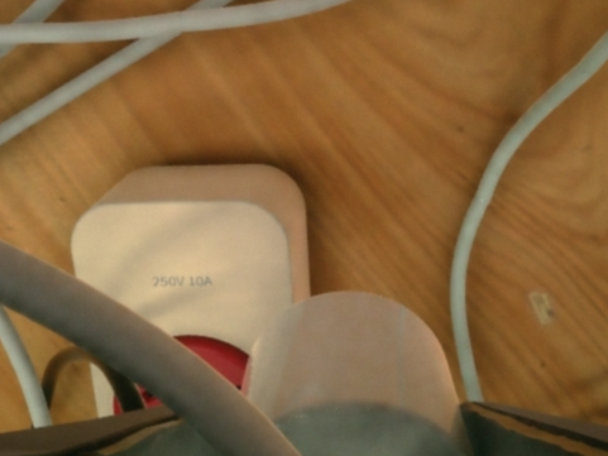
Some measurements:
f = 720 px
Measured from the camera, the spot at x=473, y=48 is 16 cm away.
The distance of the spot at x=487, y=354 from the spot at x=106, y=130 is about 11 cm.
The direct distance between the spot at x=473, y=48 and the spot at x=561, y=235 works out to 5 cm.
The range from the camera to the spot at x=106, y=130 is 17 cm.
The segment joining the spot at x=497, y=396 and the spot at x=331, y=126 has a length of 8 cm.
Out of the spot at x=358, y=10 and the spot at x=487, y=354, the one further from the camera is the spot at x=487, y=354.
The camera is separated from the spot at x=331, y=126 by 17 cm.
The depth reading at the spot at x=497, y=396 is 19 cm.
